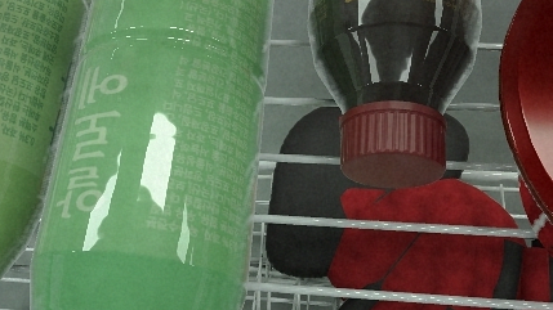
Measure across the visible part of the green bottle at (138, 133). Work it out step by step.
Actual size ≈ 5.8 cm
Endpoints: (62, 127), (260, 145)
Size in the image = √((260 − 62)² + (145 − 127)²) = 199 px
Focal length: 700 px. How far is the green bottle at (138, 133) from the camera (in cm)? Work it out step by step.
Depth = focal length × actual size / size in the image = 700 × 5.8 / 199 = 20.4 cm
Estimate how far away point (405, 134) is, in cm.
19.8
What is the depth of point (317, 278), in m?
0.476
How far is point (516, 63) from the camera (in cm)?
17.9
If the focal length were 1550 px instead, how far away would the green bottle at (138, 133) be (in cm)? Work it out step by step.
Depth = focal length × actual size / size in the image = 1550 × 5.8 / 199 = 45.2 cm
